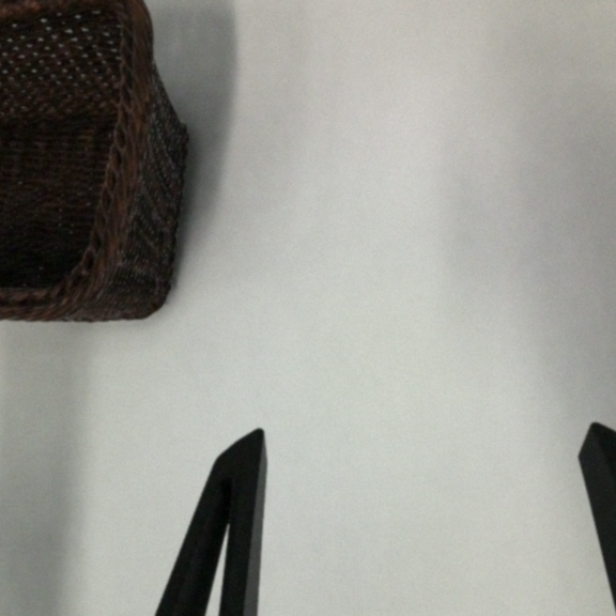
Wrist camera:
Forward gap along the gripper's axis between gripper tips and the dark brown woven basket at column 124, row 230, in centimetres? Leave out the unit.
20.0
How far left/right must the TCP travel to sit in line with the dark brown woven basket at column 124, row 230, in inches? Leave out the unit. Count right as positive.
-4.5
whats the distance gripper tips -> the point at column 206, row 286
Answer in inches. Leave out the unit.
12.7
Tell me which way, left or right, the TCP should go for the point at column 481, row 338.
right
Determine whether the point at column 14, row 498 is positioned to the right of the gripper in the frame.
nope
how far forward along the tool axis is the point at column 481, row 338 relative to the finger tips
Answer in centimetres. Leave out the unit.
18.4
